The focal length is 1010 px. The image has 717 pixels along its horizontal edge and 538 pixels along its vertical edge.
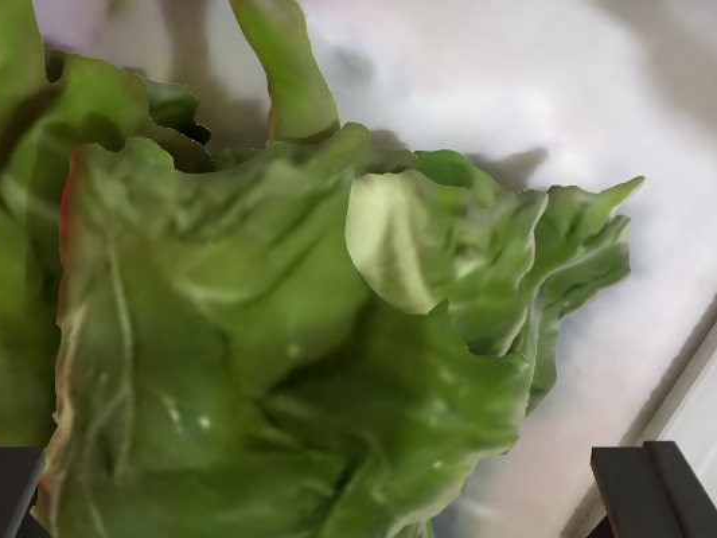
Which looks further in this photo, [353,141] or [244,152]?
[244,152]

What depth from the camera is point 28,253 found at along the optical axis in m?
0.23

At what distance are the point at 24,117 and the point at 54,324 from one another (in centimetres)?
4.8

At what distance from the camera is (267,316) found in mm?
199

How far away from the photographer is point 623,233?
253 millimetres

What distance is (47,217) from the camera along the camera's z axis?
22.5cm

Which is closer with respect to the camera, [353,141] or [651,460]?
[651,460]

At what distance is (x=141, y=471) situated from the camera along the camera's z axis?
214 mm

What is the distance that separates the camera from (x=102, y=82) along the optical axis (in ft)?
0.72

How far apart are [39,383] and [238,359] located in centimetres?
6.2

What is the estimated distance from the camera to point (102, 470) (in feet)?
0.71

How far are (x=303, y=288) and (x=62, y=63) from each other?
0.08 meters

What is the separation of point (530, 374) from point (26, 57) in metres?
0.14

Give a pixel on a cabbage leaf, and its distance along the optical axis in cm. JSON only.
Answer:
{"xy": [409, 233], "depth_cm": 19.7}

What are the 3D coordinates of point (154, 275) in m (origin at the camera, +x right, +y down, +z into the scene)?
(-0.040, 0.001, 0.196)

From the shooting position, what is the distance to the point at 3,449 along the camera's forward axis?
144mm

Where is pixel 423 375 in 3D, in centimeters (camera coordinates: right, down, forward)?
(1.3, 2.2, 21.0)

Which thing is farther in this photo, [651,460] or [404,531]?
[404,531]
